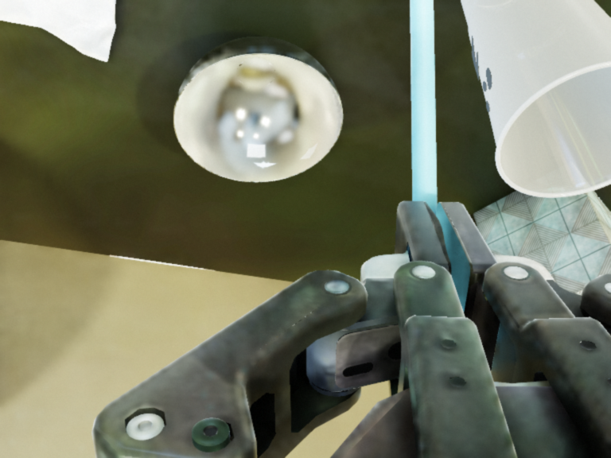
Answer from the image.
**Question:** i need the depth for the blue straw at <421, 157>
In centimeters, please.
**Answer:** 17.6

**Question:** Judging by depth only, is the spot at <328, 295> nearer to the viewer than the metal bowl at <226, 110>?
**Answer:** yes

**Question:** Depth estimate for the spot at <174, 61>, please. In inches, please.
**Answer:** 19.0

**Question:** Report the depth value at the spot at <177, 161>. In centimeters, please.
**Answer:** 56.5

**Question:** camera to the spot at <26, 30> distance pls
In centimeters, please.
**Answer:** 45.2

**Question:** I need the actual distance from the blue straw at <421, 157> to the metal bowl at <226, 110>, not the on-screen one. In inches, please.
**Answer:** 13.9

